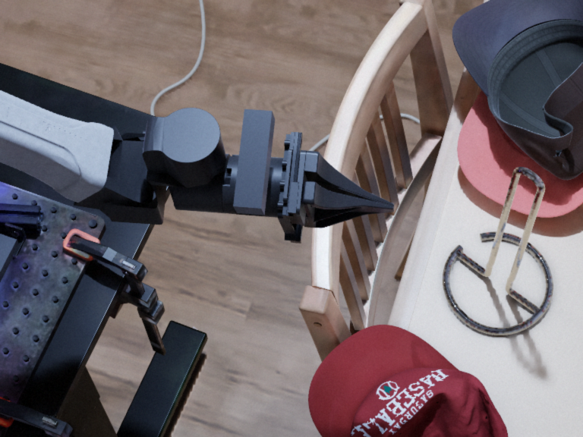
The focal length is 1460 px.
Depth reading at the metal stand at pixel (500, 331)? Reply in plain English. Depth: 1.74 meters.
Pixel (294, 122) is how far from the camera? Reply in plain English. It's 2.77 meters away.
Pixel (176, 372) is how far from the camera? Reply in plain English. 2.47 meters from the camera.
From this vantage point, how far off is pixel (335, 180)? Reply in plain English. It's roughly 1.37 meters from the lens.
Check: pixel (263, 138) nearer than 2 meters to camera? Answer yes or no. Yes
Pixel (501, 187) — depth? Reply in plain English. It's roughly 1.79 meters from the lens.
